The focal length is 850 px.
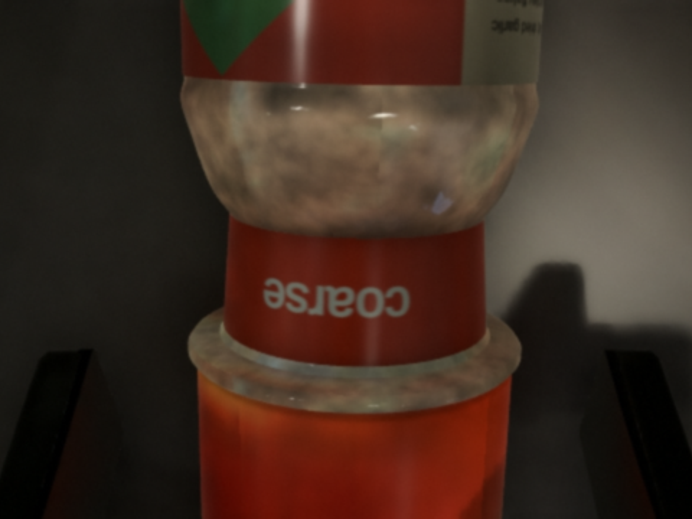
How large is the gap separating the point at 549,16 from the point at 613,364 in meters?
0.05

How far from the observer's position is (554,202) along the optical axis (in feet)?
0.44

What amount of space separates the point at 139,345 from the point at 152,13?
0.176 ft

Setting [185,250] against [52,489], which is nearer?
[52,489]

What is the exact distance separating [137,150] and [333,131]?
5.7 cm

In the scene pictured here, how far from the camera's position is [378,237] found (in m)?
0.10

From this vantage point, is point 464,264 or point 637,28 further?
point 637,28

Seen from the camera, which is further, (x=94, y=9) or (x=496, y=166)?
(x=94, y=9)

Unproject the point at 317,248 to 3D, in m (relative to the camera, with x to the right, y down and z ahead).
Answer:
(-0.003, -0.001, 0.097)

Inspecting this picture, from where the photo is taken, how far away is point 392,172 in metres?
0.09

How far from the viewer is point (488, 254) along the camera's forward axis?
13.6 centimetres

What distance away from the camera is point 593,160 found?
0.13 meters

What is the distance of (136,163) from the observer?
0.14m

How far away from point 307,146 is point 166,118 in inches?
2.01

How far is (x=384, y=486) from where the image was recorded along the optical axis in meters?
0.10

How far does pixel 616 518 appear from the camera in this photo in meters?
0.11

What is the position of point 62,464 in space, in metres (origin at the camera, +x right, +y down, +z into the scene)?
(-0.035, 0.025, 0.104)
